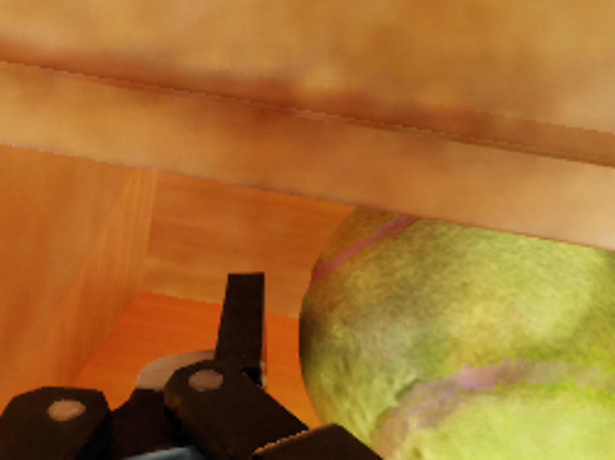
> Check whether the distance from the camera to point (505, 397) exceeds 0.23 metres.
(A) No (B) Yes
A
> In this picture, how far from the camera is point (422, 96)?
(A) 0.044 metres (B) 0.086 metres
B
> How far away from the viewer does point (20, 33) sit?
(A) 0.048 metres (B) 0.149 metres (C) 0.260 metres (D) 0.085 metres
D
> How much distance separates the camera from point (268, 55)?
(A) 0.026 metres (B) 0.151 metres (C) 0.085 metres (D) 0.047 metres
C
> distance from camera to point (552, 387)?
(A) 0.260 metres (B) 0.128 metres
B
